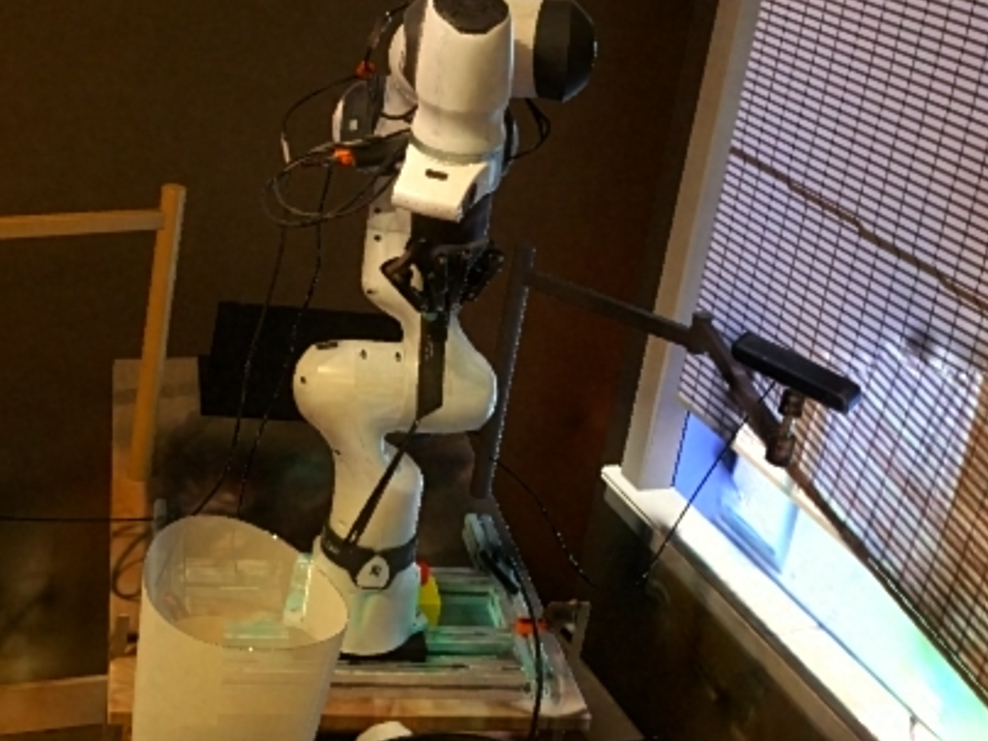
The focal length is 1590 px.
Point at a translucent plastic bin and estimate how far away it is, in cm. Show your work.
Location: (204, 578)
Opposite edges: (134, 683), (327, 697)
Apparent span = √((327 - 134)² + (697 - 683)²) = 194 px
True span ≈ 19.3 cm
Distance = focal length × true span / apparent span = 1590 × 19.3 / 194 = 158.2 cm
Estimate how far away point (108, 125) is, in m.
2.71
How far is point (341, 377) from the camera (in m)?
1.91
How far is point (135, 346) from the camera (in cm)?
285.6
